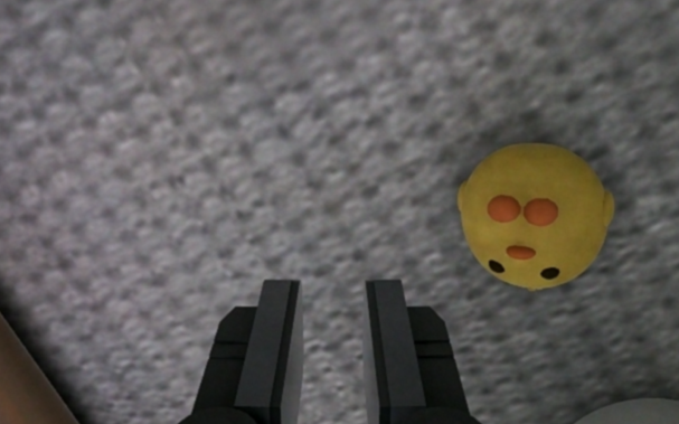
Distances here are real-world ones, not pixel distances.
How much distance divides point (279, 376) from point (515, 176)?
0.079 metres

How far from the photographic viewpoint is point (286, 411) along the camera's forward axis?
0.368ft

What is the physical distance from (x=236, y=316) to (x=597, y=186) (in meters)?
0.087

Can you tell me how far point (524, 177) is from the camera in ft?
0.531

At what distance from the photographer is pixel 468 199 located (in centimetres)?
17.3

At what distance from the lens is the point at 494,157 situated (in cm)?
17.0

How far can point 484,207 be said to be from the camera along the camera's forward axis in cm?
16.7

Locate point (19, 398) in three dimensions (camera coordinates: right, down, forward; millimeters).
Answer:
(-95, 56, 218)

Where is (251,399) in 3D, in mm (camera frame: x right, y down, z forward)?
(-13, 27, 104)

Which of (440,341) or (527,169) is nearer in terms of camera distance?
(440,341)

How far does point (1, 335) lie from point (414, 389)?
0.158 m

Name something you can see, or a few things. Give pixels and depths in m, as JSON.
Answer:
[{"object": "small yellow toy", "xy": [546, 228], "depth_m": 0.161}]

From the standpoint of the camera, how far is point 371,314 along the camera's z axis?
123 mm

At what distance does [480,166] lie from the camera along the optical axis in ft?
0.566

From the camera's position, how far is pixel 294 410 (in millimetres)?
126

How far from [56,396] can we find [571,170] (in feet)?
0.561

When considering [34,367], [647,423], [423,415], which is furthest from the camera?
[34,367]

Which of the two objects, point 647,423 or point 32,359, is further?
point 32,359
